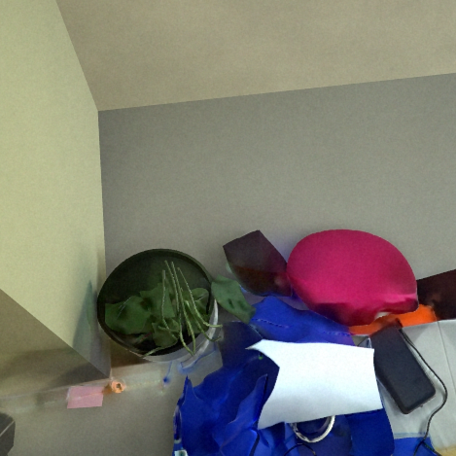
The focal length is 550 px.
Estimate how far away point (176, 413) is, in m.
0.99
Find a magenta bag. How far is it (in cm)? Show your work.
Location: (360, 289)
Edges: (294, 290), (408, 262)
Size in the image = √((408 − 294)² + (290 − 262)²) = 117 px
Actual size ≈ 25.0 cm
Depth = focal length × actual size / size in the image = 550 × 25.0 / 117 = 117.5 cm
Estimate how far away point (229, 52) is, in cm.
122.8
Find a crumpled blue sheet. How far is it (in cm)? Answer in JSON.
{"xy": [240, 445], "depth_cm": 98.0}
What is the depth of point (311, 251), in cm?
114.6
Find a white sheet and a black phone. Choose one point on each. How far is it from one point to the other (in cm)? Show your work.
White sheet: pixel (316, 389), depth ≈ 101.6 cm
Black phone: pixel (412, 394), depth ≈ 106.5 cm
Gap in the image plane ≈ 19.2 cm
Depth gap = 106.5 − 101.6 = 4.9 cm
Straight-line distance = √(gap in the image plane² + depth gap²) = √(19.2² + 4.9²) = 19.8 cm
